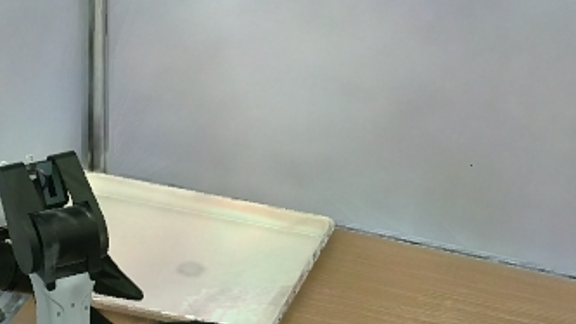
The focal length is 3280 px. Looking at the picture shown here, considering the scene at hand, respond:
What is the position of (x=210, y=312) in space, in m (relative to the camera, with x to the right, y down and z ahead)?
(-0.099, 0.191, 4.169)

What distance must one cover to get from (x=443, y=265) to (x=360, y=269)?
110 millimetres

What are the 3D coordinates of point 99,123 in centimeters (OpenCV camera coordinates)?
(-25.4, -5.1, 441.5)

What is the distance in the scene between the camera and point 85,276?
3.588m

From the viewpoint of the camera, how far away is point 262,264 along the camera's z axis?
14.013 ft

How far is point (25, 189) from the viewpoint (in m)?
3.569

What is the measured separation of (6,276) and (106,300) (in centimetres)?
32.7

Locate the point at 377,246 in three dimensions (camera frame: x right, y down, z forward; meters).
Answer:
(0.118, 0.112, 4.321)

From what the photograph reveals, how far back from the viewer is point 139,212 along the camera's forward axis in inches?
172.12

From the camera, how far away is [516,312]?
4.197m

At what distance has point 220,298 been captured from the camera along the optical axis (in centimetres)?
419.8

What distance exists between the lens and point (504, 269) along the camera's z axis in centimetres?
428.4

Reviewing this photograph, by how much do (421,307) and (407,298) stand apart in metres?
0.026

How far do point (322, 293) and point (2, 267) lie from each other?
1.791 ft

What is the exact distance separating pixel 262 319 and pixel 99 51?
45.6cm

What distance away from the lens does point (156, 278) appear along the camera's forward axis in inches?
166.73

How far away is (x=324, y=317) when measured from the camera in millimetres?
4172

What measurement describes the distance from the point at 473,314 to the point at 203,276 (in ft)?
1.158
